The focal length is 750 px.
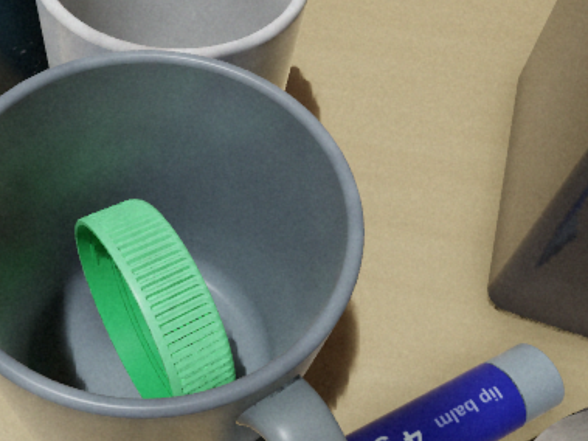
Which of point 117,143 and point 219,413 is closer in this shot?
point 219,413

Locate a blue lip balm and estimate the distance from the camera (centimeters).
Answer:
(397, 435), 20.4 centimeters

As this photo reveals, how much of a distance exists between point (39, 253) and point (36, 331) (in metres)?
0.027

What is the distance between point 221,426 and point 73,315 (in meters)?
0.094

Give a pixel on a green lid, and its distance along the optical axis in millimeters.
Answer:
(186,353), 168 millimeters

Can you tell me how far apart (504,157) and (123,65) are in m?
0.169

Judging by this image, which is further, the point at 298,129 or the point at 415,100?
the point at 415,100

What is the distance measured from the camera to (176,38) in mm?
269

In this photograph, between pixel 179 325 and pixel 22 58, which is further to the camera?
pixel 22 58

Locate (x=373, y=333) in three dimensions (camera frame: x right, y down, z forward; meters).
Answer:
(0.025, 0.036, 0.243)

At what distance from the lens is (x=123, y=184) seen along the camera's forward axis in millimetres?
206

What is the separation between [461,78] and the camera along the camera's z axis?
31.4cm

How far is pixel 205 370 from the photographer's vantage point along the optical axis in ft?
0.567

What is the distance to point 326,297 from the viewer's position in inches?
6.18

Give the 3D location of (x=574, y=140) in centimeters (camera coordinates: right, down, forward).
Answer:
(7.3, -2.1, 20.6)

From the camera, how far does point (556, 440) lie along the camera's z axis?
0.198 metres

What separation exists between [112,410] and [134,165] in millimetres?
89

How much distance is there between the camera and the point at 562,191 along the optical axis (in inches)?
8.06

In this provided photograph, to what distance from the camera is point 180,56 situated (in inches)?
6.88
